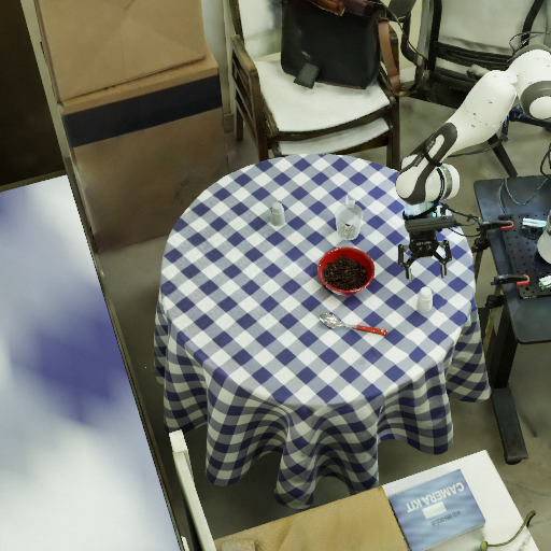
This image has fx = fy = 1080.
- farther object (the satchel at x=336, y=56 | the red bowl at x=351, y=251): satchel
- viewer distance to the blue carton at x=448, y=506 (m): 2.6
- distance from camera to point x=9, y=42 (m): 3.9
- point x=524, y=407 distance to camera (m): 3.7
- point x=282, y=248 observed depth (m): 3.2
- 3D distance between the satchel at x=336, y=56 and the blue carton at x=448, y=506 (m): 1.8
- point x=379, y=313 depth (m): 3.0
